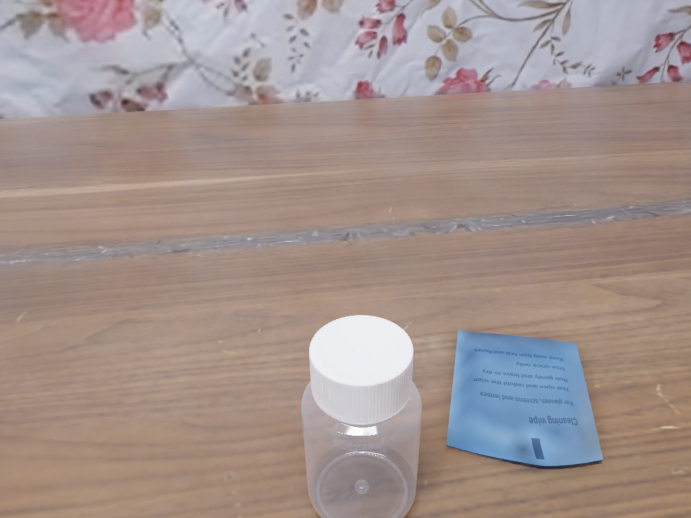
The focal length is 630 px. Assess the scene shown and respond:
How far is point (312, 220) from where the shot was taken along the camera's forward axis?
17.89 inches

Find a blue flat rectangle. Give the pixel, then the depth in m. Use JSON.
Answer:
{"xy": [503, 420], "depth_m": 0.291}

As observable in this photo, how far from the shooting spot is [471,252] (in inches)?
16.39

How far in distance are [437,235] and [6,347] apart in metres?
0.274

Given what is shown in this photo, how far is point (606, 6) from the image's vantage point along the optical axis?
0.651 meters

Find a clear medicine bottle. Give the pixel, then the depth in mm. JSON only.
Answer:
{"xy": [369, 461], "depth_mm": 221}

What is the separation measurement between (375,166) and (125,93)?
296 mm

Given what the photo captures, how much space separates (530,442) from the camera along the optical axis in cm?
28.1

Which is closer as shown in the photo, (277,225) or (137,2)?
(277,225)

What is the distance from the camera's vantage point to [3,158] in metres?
0.554

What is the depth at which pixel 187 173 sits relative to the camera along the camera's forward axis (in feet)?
1.715

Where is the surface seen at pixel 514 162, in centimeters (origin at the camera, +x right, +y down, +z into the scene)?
(14.3, -8.2, 53.0)

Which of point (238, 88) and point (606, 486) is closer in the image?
point (606, 486)

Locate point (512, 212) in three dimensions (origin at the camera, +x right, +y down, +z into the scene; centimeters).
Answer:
(12.3, -3.4, 46.0)

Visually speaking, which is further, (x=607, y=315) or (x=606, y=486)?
(x=607, y=315)

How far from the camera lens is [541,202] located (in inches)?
18.54

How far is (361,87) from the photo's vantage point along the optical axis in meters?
0.673

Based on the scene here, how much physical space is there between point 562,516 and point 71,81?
0.607 m

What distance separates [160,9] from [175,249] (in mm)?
309
